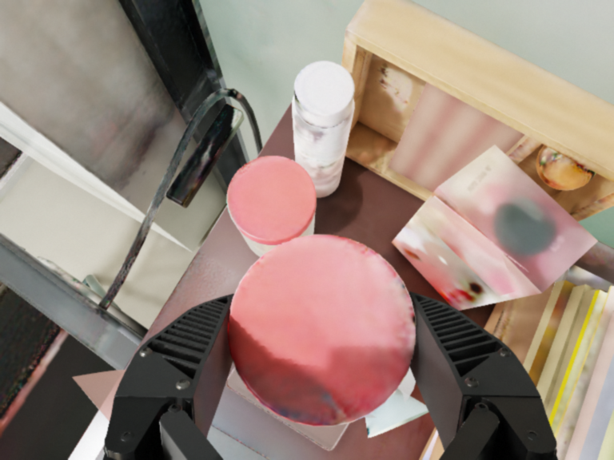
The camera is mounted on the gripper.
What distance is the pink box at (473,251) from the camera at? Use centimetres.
33.0 centimetres.

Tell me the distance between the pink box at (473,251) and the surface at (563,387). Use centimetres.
11.7 centimetres.

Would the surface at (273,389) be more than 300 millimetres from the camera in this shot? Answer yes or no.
No.

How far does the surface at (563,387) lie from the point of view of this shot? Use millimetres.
337 millimetres.

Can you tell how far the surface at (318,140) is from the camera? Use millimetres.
358 millimetres.

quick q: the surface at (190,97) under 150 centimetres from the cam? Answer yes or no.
Yes.

